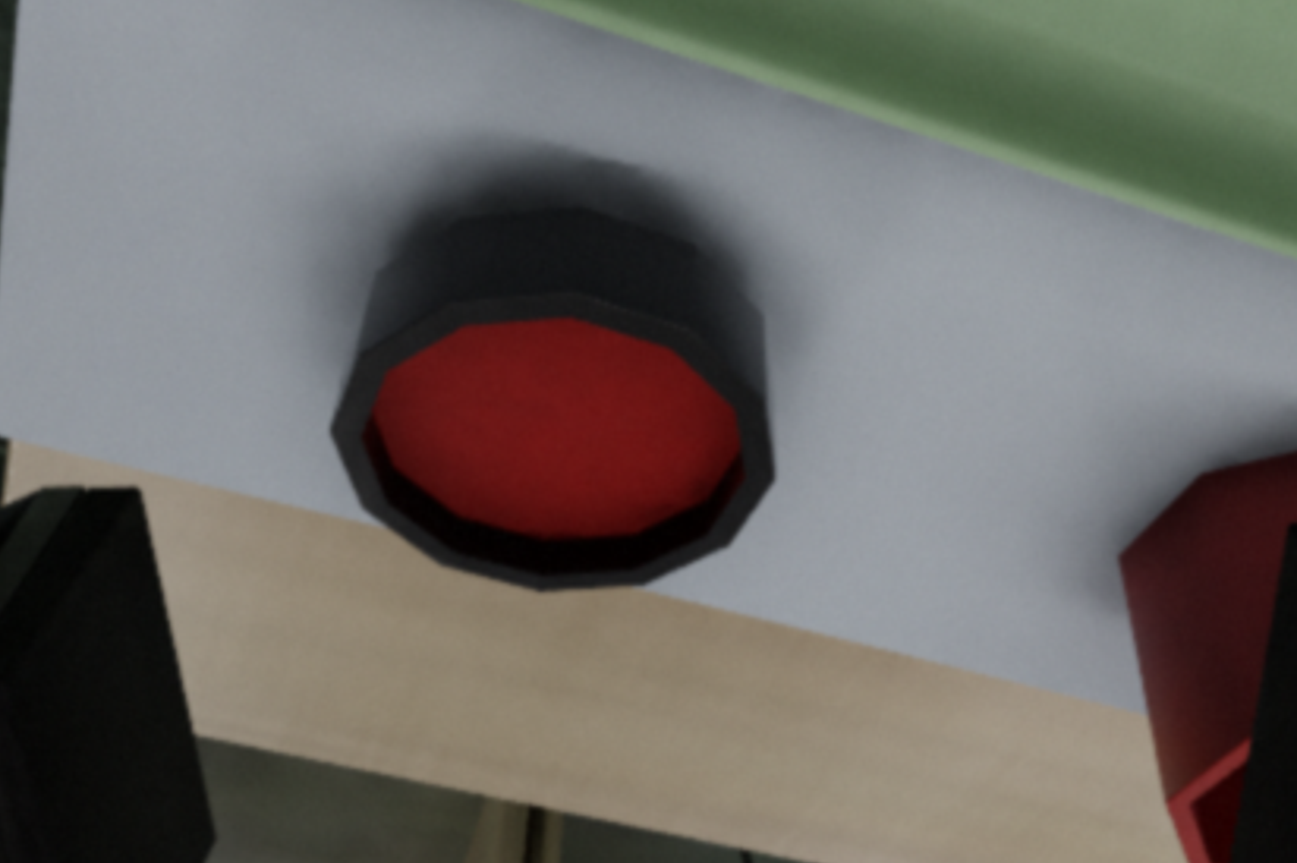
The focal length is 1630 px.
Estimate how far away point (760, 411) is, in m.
0.182
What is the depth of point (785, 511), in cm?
22.8
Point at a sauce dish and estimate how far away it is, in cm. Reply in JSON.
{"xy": [517, 388], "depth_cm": 18.9}
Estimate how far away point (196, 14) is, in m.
0.170
